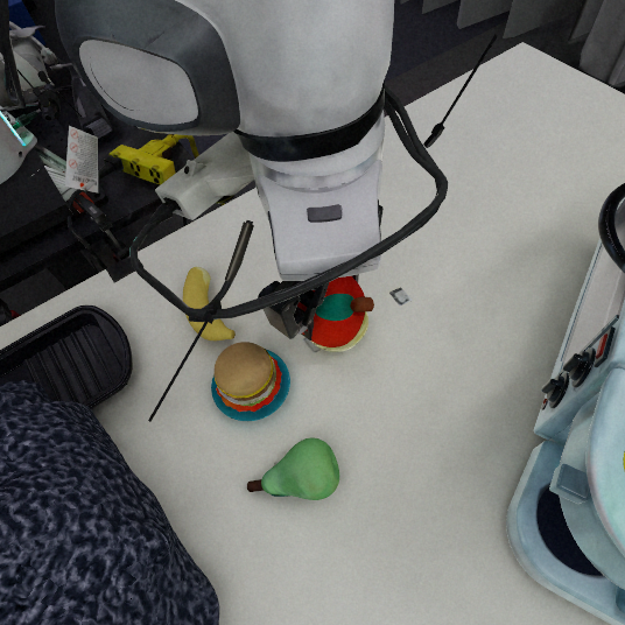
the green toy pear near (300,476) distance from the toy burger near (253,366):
128 mm
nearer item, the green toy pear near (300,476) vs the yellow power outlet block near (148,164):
the green toy pear
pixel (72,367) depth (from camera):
595 mm
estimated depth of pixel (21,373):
599 mm
